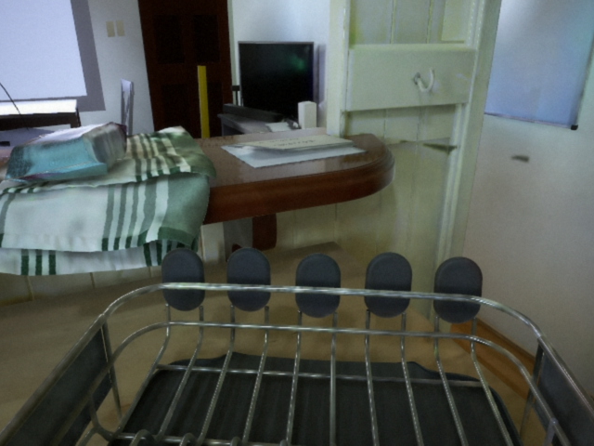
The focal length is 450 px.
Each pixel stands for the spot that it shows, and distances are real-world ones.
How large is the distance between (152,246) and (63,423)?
0.207m

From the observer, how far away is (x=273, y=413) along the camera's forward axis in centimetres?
36.2

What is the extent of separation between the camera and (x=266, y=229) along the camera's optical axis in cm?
55.0

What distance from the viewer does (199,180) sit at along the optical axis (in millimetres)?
492

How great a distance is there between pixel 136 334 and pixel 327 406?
0.168 meters

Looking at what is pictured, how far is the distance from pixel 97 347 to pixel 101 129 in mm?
277

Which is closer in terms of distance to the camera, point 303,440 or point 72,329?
point 303,440

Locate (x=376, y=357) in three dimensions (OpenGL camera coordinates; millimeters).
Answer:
(83, -141, -471)

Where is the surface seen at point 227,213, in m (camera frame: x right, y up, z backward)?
(-0.078, 0.011, -0.503)

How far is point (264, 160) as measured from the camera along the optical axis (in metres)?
0.598

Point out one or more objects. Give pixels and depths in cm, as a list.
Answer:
- papers [250, 151]: 63.9 cm
- teal packet [26, 168]: 45.7 cm

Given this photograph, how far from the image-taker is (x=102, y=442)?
0.372 meters

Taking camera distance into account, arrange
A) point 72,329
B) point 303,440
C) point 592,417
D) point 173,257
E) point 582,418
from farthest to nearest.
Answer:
point 72,329 → point 173,257 → point 303,440 → point 582,418 → point 592,417

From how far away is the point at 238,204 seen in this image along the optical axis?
1.658 ft

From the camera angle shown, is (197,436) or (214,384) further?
(214,384)

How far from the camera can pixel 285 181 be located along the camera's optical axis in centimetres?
53.0

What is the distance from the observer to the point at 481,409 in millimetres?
366

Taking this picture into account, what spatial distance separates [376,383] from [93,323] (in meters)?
0.241
